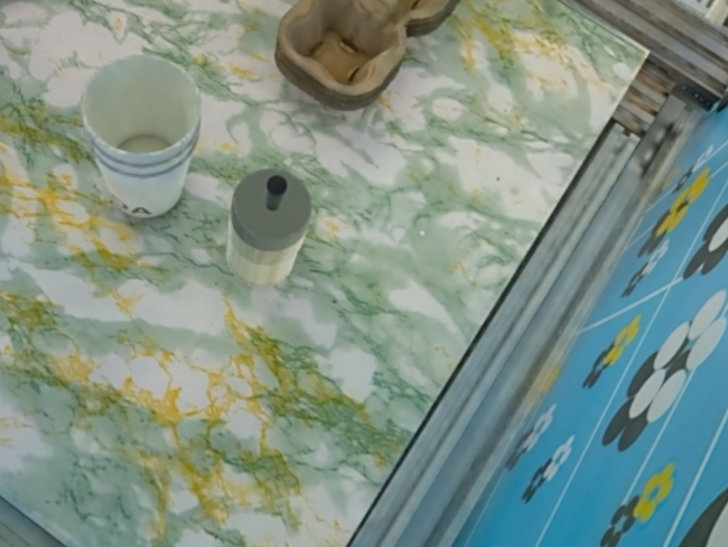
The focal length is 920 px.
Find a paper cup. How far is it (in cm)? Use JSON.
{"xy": [140, 103], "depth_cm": 75.1}
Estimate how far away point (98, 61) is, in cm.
85.9
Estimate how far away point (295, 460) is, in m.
0.73
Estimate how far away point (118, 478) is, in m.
0.71
